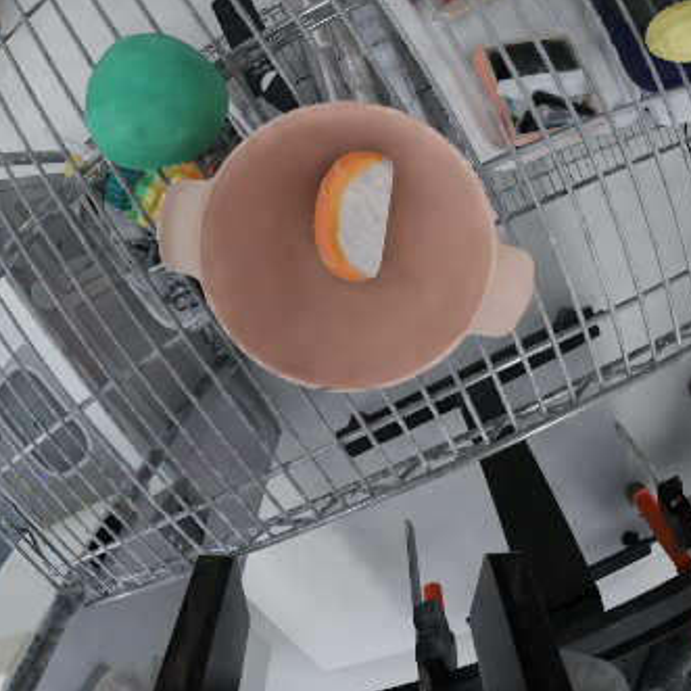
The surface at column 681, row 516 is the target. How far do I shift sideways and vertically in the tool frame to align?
Shift 26.9 cm to the right and 14.0 cm down.
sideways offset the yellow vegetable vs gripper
16.3 cm to the right, more or less.
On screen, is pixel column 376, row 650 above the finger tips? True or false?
False.
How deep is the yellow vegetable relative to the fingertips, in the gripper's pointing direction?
12.9 cm.
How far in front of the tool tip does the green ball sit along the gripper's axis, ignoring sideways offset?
The green ball is 11.5 cm ahead.
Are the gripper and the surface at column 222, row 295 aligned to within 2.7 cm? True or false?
False.
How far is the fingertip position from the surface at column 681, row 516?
About 35.0 cm from the surface at column 681, row 516.
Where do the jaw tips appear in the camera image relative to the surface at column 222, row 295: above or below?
The jaw tips appear below the surface at column 222, row 295 in the camera image.
